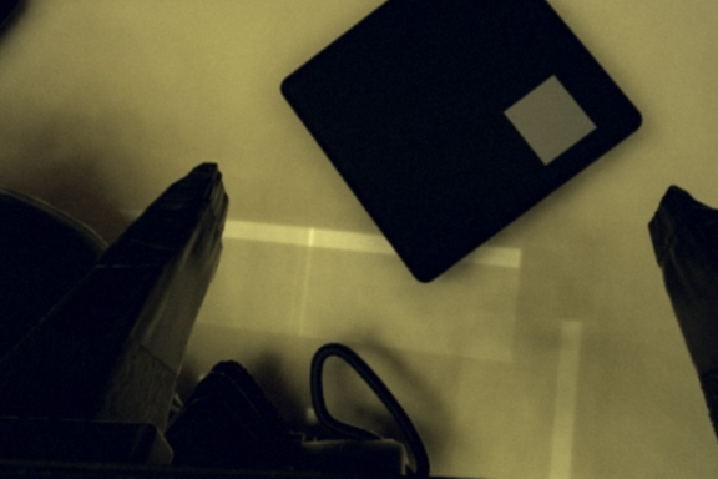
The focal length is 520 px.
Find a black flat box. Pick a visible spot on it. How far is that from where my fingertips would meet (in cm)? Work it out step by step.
Where the fingertips would meet: at (441, 184), depth ≈ 12.5 cm
Black flat box: at (473, 125), depth ≈ 18.7 cm
Forward = object depth − fingertip depth = 18.7 − 12.5 = 6.2 cm
Right of the fingertips ≈ 1.7 cm
Down from the fingertips ≈ -2.4 cm
Straight-line distance = √(forward² + right² + down²) = √(6.2² + 1.7² + (-2.4)²) = 6.9 cm
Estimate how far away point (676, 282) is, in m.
0.108
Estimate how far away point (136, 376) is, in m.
0.079
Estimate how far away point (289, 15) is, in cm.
21.5
